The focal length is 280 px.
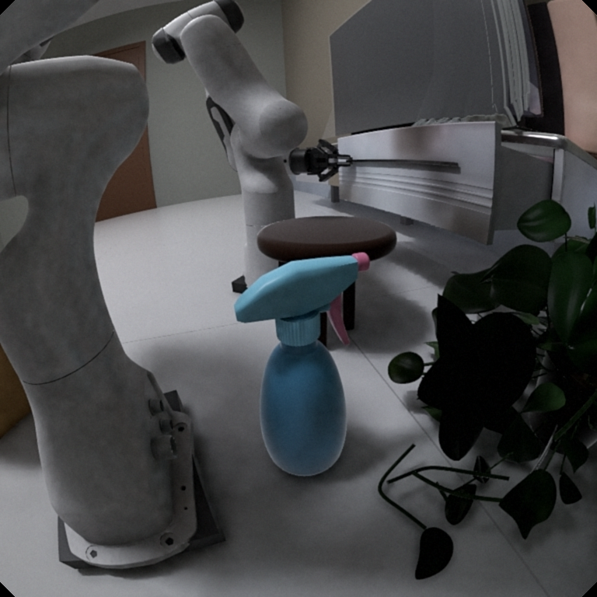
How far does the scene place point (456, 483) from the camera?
0.218m

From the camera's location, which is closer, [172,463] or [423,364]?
[172,463]

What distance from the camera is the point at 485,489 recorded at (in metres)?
0.202

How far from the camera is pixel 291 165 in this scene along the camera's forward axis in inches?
29.93

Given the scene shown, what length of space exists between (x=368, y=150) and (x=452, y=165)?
11.43 inches

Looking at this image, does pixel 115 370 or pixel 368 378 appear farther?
pixel 368 378

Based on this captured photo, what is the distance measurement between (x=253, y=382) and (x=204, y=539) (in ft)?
0.767

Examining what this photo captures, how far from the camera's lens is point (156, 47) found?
0.381m

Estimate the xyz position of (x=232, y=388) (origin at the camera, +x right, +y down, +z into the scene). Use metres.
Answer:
(-0.093, 0.126, 0.378)

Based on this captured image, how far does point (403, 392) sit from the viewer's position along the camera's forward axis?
350 mm

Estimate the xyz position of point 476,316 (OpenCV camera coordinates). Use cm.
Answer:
(36.7, 3.8, 50.3)

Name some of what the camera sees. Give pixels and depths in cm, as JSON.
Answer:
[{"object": "cabinet drawer", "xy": [417, 167], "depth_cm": 47.2}, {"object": "blue spray bottle", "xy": [288, 385], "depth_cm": 20.4}]

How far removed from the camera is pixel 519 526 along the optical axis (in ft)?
0.410

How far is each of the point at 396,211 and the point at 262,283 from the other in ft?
1.620

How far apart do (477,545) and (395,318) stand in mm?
417

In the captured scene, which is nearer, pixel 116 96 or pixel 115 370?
pixel 116 96

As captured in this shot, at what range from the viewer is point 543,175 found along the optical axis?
35.6cm

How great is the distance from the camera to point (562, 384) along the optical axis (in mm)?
196
